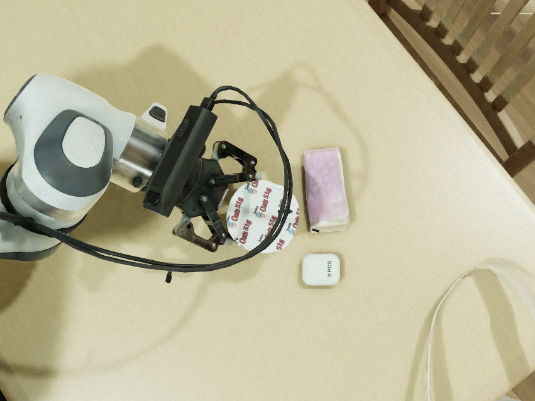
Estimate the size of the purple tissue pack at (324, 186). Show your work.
Real size ≈ 12.1 cm
Opposite edges: (319, 149), (331, 231)
Size in pixels = √((331 − 319)² + (231 − 149)²) = 83 px
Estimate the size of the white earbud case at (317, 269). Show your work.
Real size ≈ 5.4 cm
Opposite edges: (301, 269), (340, 269)
Size in pixels = 340 − 301 = 39 px
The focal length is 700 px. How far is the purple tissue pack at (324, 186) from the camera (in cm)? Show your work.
Distance = focal length × real size / size in pixels = 700 × 12.1 / 83 = 102.0 cm
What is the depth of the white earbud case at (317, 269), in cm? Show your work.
Distance = focal length × real size / size in pixels = 700 × 5.4 / 39 = 96.9 cm
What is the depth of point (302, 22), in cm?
109.7
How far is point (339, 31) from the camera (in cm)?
109.3
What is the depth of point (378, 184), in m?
1.034
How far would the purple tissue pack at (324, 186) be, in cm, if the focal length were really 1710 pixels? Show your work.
Distance = focal length × real size / size in pixels = 1710 × 12.1 / 83 = 249.3 cm
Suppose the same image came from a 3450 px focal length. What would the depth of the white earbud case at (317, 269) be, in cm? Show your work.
Distance = focal length × real size / size in pixels = 3450 × 5.4 / 39 = 477.7 cm
